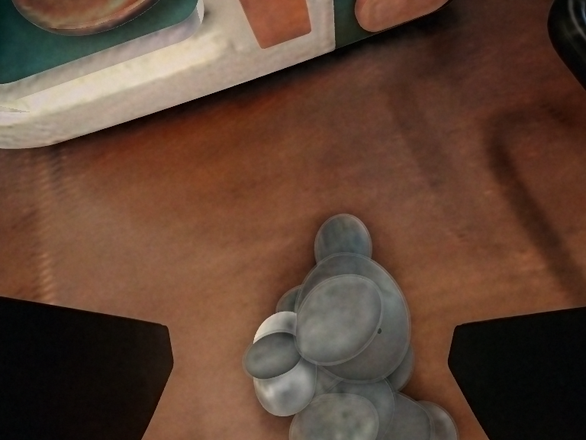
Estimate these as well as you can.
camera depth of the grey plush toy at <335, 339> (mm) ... 78
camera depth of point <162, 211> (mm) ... 142
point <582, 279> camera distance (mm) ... 112
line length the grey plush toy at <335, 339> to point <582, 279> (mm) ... 91
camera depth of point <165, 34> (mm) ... 124
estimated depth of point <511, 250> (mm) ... 118
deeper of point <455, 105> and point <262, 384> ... point <455, 105>
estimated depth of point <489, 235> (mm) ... 120
